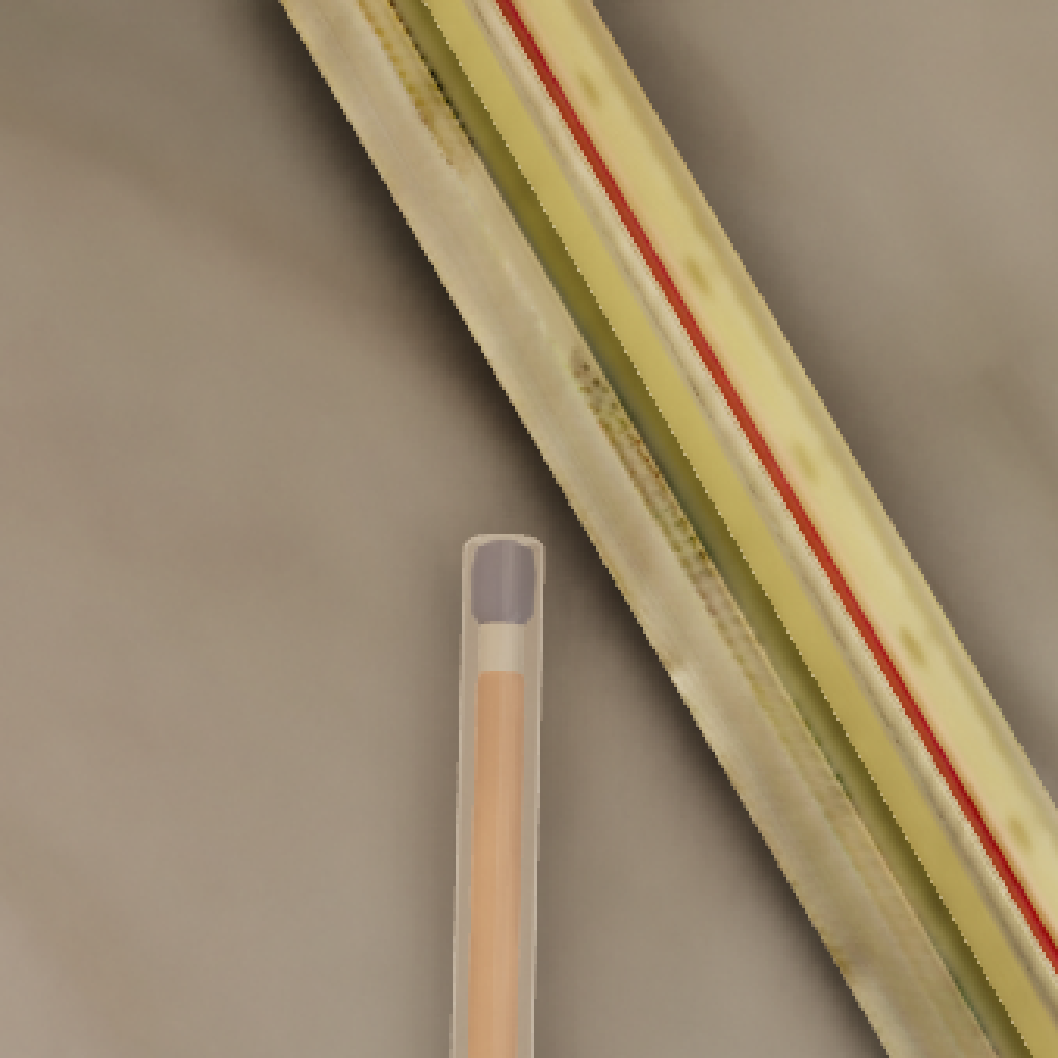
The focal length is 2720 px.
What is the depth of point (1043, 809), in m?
0.26
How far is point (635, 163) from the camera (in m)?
0.25
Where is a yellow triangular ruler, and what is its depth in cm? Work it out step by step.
Pixel: (1053, 1009)
Edges: (705, 736), (938, 602)
Apparent span = √((938 - 705)² + (736 - 602)²) = 269 px
Physical span ≈ 2.5 cm
Distance = focal length × physical span / apparent span = 2720 × 2.5 / 269 = 25.3 cm
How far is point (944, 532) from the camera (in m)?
0.27
